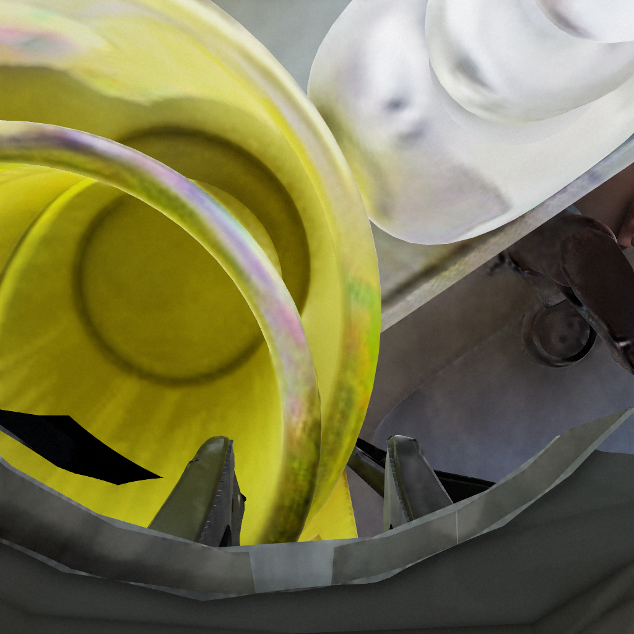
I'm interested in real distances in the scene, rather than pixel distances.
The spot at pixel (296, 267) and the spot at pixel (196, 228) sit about 13.9 centimeters from each other.
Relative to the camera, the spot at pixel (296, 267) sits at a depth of 24.9 centimeters.
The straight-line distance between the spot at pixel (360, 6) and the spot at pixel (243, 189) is 12.9 centimeters.
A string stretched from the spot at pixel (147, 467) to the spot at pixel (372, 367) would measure 9.8 centimeters.
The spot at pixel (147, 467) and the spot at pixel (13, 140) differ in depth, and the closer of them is the spot at pixel (13, 140).
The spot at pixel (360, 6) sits 12.0 centimeters from the camera.
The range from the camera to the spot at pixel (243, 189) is 24.4 centimeters.
